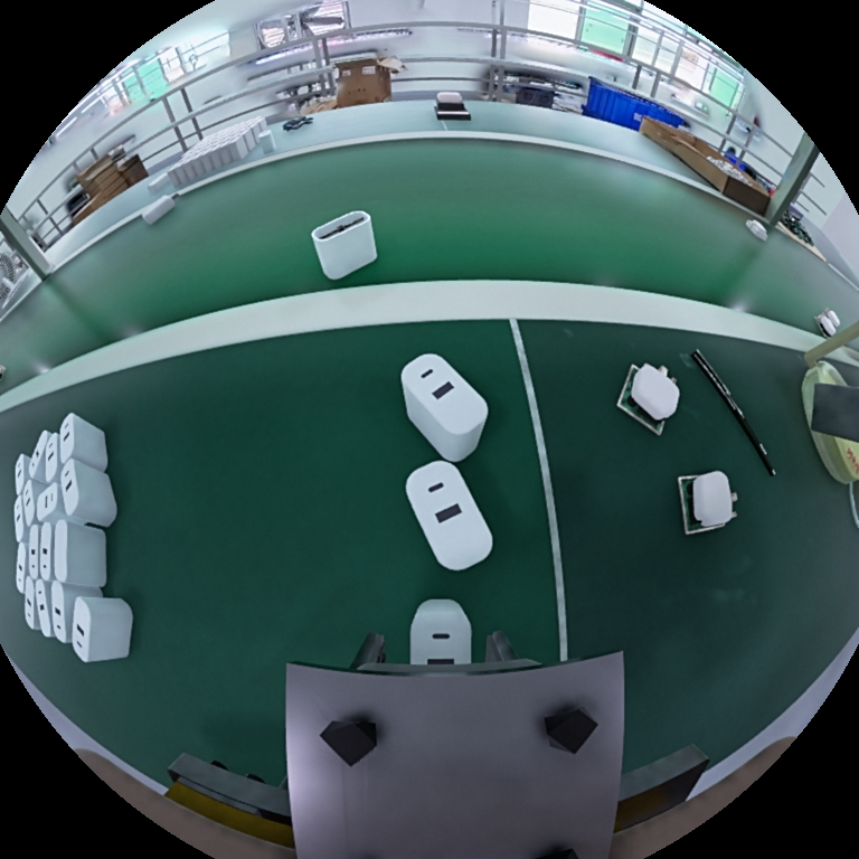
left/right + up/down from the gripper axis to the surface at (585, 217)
174 mm right; 353 mm up
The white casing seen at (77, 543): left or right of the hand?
Left
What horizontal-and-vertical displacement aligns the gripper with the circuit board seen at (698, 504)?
163 mm right; 51 mm up
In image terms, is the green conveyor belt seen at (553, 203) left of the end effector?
No
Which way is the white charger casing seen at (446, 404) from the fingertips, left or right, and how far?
6 mm right
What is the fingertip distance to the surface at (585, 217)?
~415 mm
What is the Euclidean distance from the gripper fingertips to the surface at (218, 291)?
~337 mm
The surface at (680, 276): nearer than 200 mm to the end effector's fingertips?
No
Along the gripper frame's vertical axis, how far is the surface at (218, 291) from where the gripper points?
243 mm up
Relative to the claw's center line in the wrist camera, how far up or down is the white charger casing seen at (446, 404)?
109 mm up
